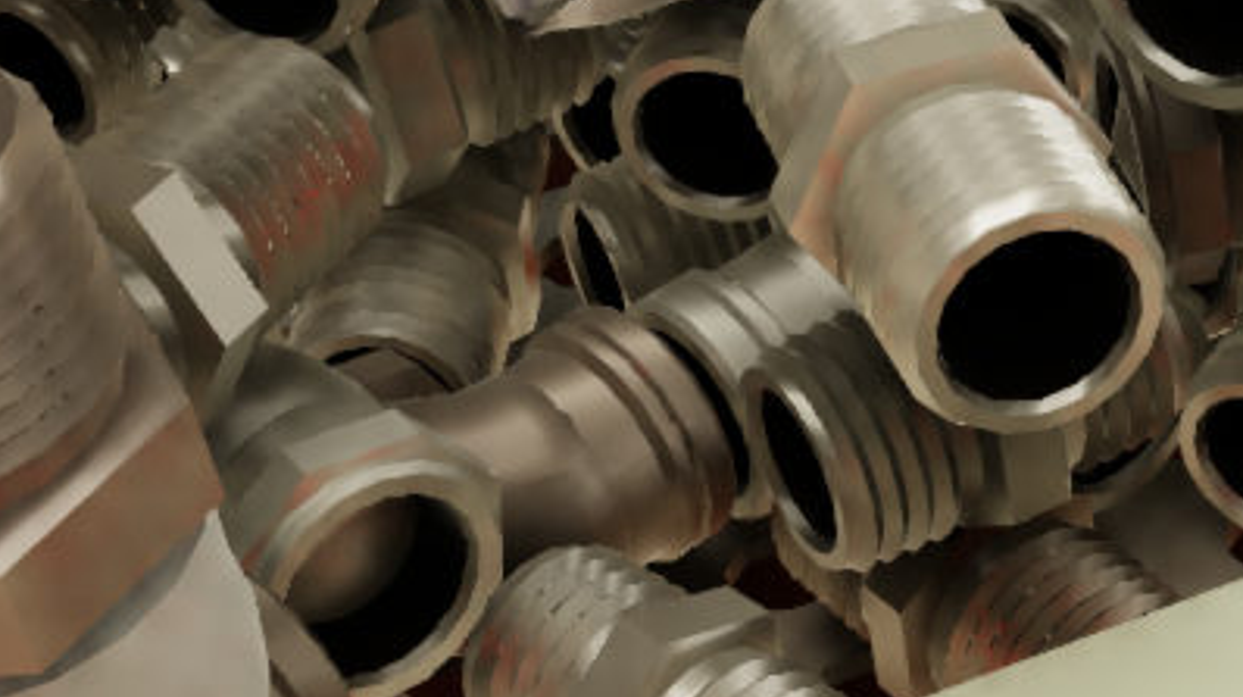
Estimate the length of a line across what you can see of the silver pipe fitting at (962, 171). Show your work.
Actual size ≈ 2.1 cm
Edge pixels: (829, 274), (1068, 91)
Apparent size = √((1068 - 829)² + (274 - 91)²) = 301 px
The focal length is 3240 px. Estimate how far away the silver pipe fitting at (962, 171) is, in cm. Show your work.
Depth = focal length × actual size / apparent size = 3240 × 2.1 / 301 = 22.6 cm
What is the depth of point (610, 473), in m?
0.264
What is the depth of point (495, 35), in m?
0.282
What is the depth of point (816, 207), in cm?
22.9
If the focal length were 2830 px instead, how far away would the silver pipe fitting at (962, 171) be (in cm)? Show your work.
Depth = focal length × actual size / apparent size = 2830 × 2.1 / 301 = 19.7 cm
